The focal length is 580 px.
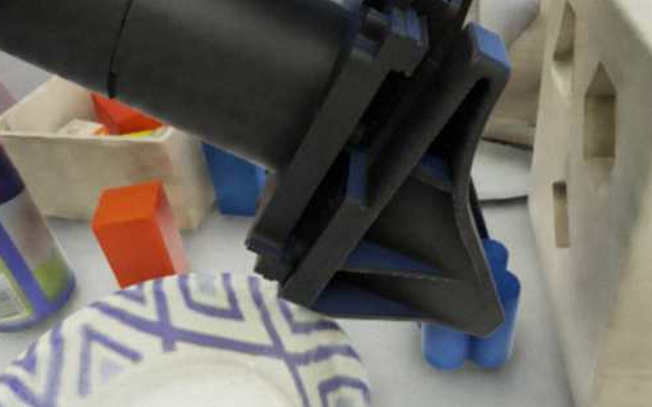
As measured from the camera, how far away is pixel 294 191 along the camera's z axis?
171 mm

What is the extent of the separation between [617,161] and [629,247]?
0.97 inches

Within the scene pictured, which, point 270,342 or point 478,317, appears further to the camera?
point 270,342

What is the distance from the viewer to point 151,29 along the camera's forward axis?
0.507ft

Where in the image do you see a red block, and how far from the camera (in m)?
[143,233], 0.262 m

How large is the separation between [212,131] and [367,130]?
0.047 metres

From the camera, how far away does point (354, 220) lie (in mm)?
165

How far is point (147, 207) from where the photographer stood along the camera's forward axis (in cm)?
26.2

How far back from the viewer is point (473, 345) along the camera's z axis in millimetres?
238

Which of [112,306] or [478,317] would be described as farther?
[112,306]

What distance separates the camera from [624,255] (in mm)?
167

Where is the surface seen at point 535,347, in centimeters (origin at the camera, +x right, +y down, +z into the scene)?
(8.8, 6.1, 25.0)

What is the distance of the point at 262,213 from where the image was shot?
0.581 feet

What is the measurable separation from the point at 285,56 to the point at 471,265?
9.4cm

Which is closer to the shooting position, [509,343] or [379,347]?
[509,343]

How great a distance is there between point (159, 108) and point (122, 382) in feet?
0.450

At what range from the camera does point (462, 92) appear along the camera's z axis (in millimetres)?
139

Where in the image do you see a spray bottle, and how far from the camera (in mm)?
(12, 263), 268 mm

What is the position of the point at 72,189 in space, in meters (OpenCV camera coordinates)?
(-0.154, -0.009, 0.348)
